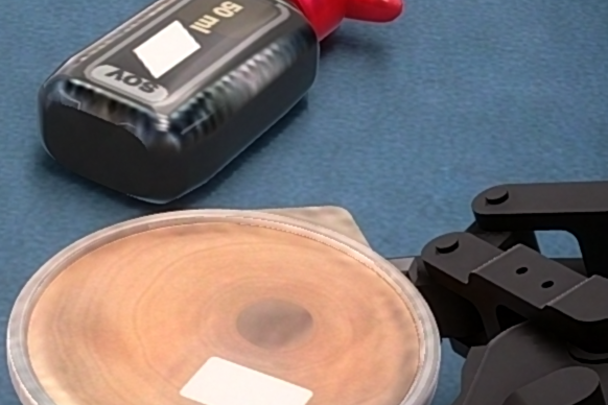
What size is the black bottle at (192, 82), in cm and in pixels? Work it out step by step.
True size ≈ 7.8 cm
Opposite edges: (65, 167), (300, 11)
Size in pixels = √((300 - 65)² + (167 - 11)²) = 282 px
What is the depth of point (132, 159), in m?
0.58
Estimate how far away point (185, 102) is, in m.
0.58
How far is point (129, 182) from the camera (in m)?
0.59
